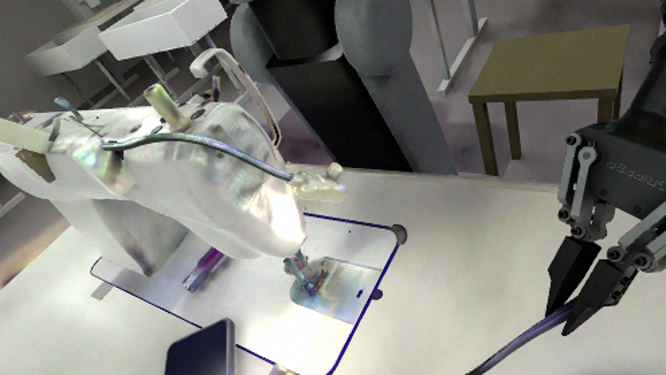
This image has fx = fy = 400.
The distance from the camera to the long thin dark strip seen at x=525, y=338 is twenty-five centimetres.
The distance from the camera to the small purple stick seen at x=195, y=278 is fifty-one centimetres.
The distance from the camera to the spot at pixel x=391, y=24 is fifty-five centimetres.
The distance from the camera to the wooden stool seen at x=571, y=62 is one hundred two centimetres.
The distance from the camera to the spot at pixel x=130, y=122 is thirty-six centimetres.
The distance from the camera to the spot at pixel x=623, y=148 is twenty-one centimetres.
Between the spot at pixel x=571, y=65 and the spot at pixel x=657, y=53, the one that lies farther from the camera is the spot at pixel x=571, y=65.
